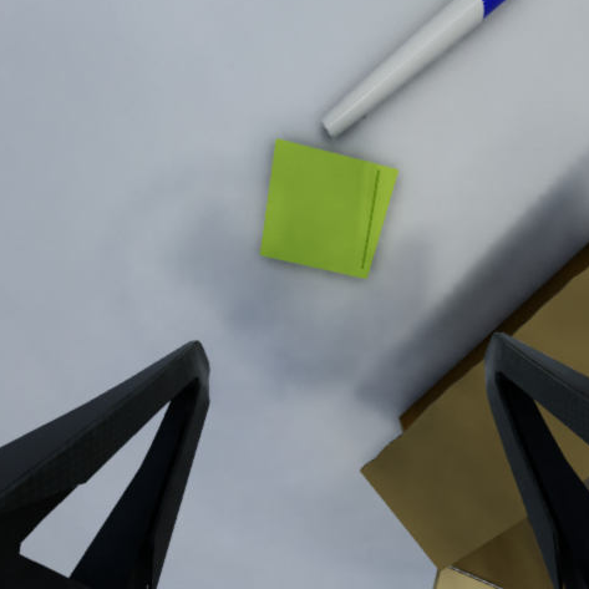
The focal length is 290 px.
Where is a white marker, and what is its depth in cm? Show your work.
Position in the image: (370, 95)
Edges: (394, 52), (414, 75)
Span in pixels = √((414 − 394)² + (75 − 52)²) = 30 px
Actual span ≈ 1.6 cm
Distance from the camera = focal length × actual span ÷ span in pixels = 290 × 1.6 ÷ 30 = 15.5 cm
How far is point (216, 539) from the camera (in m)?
0.338
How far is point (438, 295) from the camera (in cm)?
22.1
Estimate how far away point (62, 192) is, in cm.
19.3
